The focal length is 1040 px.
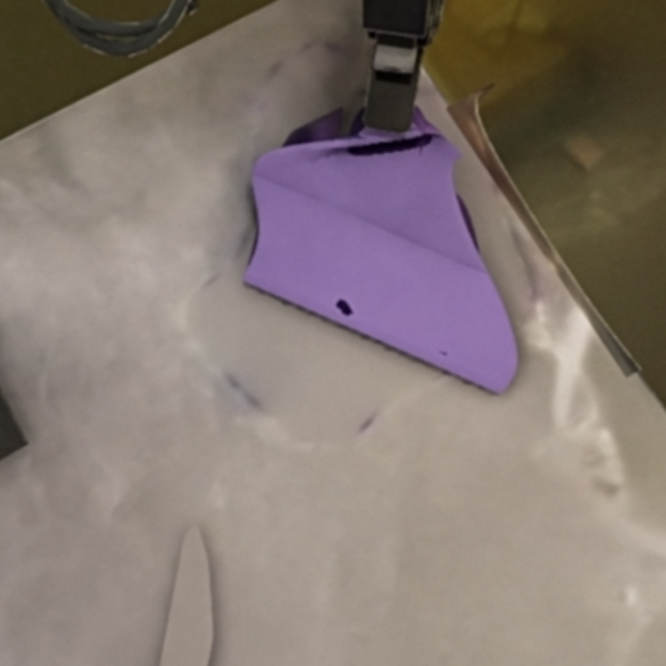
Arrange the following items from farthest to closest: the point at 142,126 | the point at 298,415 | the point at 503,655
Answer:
the point at 142,126 > the point at 298,415 > the point at 503,655

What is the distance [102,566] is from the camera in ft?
1.473

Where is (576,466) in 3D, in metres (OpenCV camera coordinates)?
(0.106, 0.058, 0.457)

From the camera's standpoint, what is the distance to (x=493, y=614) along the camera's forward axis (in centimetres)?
44.0

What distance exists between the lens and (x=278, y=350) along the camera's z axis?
0.474 metres

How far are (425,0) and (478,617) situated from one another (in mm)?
254

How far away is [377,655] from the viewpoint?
43.7 cm

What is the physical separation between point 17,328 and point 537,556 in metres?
0.255

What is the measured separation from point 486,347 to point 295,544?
12.0 cm

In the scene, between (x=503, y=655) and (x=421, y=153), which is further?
(x=421, y=153)

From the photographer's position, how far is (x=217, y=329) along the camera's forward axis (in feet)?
1.566

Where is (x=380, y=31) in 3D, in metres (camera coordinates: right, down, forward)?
(0.020, -0.126, 0.428)

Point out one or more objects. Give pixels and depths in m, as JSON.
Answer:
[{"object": "purple cloth", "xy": [415, 244], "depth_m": 0.473}]

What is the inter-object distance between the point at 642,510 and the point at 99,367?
248mm

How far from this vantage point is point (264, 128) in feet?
1.659

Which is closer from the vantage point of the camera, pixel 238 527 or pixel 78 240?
pixel 238 527

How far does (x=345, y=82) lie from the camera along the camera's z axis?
1.679 feet

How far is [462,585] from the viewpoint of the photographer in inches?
17.47
